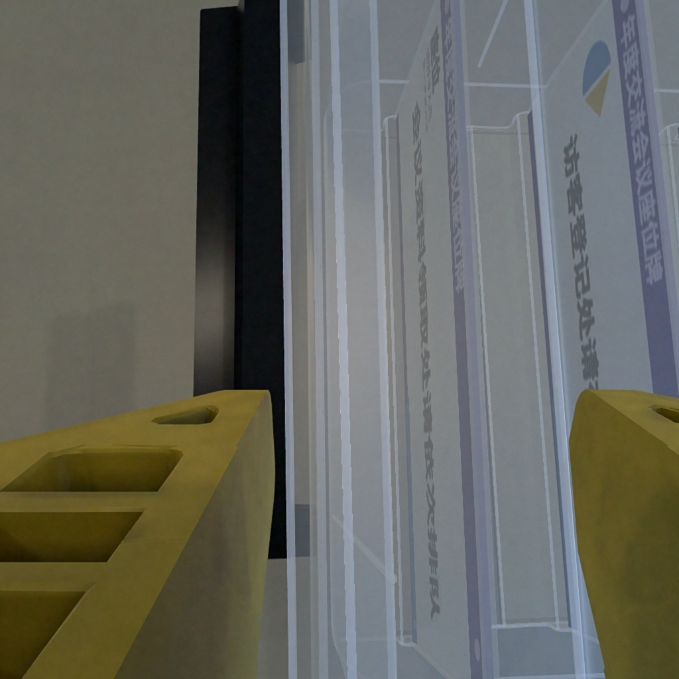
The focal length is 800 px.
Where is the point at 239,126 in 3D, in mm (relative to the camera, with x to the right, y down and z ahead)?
(-23, -49, 184)

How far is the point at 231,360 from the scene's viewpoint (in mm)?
178

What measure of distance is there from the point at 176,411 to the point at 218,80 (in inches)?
5.33

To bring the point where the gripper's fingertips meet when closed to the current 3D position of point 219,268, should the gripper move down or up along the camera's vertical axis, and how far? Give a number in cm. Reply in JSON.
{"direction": "up", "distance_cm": 2.7}

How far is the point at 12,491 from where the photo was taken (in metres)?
0.058

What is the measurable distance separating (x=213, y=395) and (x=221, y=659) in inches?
1.13

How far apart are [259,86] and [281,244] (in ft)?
0.123

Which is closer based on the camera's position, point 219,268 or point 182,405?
point 182,405

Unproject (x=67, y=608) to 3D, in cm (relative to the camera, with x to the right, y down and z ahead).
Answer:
(-1.5, 1.5, 4.4)

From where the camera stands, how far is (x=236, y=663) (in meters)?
0.068

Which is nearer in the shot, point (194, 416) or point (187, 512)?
point (187, 512)

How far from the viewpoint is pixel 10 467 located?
0.061m

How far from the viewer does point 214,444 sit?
0.067m

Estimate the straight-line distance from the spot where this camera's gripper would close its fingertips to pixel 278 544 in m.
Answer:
0.081

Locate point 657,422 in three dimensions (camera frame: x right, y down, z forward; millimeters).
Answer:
(29, 8, 73)

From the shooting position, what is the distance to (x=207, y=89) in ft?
0.630

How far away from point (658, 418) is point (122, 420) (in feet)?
0.162

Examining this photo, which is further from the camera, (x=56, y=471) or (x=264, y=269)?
(x=264, y=269)

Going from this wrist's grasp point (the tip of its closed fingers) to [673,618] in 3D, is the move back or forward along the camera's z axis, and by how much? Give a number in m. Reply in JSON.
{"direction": "back", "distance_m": 0.025}

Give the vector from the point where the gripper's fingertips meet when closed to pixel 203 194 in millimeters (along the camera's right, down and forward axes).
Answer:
(-41, -44, 96)

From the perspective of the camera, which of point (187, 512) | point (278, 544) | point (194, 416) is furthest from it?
point (278, 544)

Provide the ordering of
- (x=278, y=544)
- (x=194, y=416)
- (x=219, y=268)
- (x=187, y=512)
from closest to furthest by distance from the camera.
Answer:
(x=187, y=512) → (x=194, y=416) → (x=278, y=544) → (x=219, y=268)

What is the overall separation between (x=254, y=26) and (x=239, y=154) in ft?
0.099

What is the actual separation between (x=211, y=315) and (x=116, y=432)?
0.112m

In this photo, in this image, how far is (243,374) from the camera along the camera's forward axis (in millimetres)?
169

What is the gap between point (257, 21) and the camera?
0.185 m

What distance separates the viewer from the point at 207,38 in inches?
7.66
